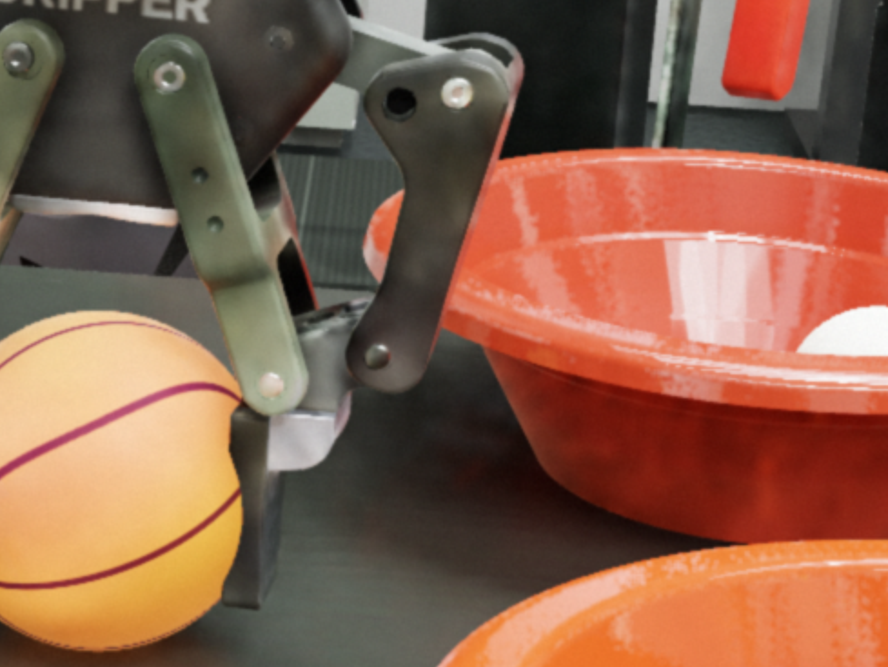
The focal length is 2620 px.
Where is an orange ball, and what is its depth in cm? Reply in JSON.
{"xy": [133, 515], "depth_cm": 45.0}
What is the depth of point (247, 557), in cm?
46.7
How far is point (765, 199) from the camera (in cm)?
64.3
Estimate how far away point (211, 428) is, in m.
0.46
